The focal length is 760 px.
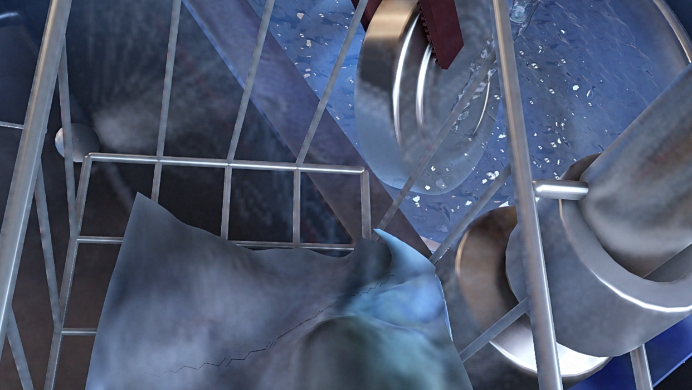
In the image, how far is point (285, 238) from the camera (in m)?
0.306

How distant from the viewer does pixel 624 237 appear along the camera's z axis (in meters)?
0.130

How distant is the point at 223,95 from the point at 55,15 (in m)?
0.167

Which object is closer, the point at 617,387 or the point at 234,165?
the point at 234,165

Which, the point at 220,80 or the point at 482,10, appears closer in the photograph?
the point at 220,80

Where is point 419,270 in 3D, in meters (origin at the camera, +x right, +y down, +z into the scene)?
(0.015, 0.015, 0.153)

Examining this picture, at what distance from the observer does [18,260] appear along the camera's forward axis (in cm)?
11.8

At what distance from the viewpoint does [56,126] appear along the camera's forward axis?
0.470 metres

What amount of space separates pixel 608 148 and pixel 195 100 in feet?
0.741

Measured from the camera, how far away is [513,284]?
149 millimetres

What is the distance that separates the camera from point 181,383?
0.161 metres

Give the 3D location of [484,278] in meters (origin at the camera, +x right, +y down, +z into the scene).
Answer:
(0.029, 0.018, 0.161)

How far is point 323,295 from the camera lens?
6.75 inches

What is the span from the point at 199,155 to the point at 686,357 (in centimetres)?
21.7

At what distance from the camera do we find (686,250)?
14.3cm

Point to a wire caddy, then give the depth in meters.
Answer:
[539, 261], 0.126 meters

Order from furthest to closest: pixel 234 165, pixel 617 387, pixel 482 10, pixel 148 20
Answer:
pixel 482 10 → pixel 148 20 → pixel 617 387 → pixel 234 165

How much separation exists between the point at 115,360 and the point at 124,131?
11.12 inches
